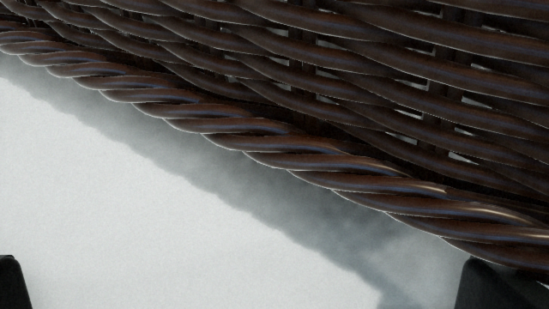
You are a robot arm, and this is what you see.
distance from camera to the spot at column 440, row 158?
Its depth is about 6.8 cm.
Quick one: the spot at column 49, row 63 nearer the lens than the spot at column 413, row 104? True or false?
false
The spot at column 200, row 264 vs the spot at column 398, row 197, which is nearer the lens?
The spot at column 398, row 197, by the look of it.
Tell me the distance from the viewpoint to the spot at column 306, row 270.
That's 9.5 cm.
Would you say the spot at column 18, row 172 sits under 20 cm away from the camera? True or false?
true
Please estimate how far the spot at column 49, row 63 lies from the spot at column 398, row 197.
It's about 9.6 cm.
